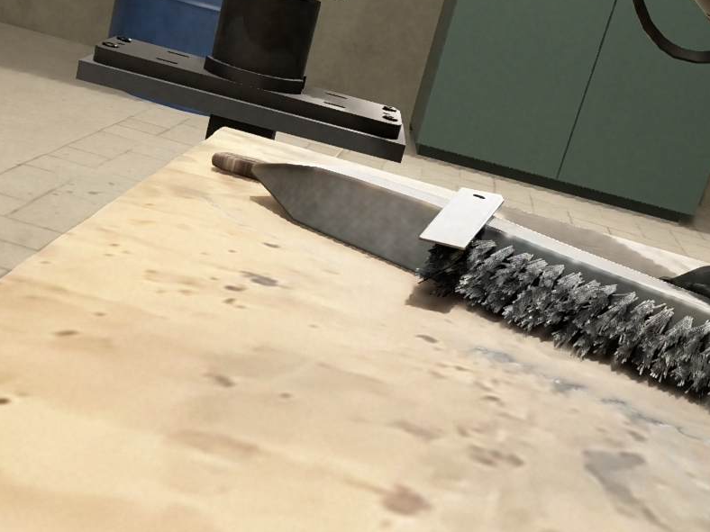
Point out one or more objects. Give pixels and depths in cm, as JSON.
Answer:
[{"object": "large grey wire brush", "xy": [382, 210], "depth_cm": 41.3}, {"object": "metal strip", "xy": [465, 212], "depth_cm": 39.7}]

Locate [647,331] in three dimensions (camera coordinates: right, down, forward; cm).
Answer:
(9.9, 2.2, 35.4)

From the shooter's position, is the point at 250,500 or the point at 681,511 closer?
the point at 250,500

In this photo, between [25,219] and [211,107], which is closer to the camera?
[211,107]

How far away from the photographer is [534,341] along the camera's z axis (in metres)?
0.37

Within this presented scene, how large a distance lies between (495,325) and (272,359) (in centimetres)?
10.9

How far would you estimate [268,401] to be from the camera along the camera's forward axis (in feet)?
0.88

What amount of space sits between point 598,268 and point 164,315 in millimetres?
163

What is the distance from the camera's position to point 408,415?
0.28 m

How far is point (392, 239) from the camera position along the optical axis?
0.41m

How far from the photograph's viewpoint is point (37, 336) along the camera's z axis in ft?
0.88

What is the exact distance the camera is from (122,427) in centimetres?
23.7

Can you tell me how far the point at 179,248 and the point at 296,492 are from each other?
6.03 inches

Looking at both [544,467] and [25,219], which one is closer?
[544,467]

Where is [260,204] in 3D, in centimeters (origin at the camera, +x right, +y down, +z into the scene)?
(-4.0, -2.6, 44.4)

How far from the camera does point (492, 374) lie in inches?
12.93

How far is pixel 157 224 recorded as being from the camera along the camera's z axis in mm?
382

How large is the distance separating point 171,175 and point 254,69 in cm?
22.1
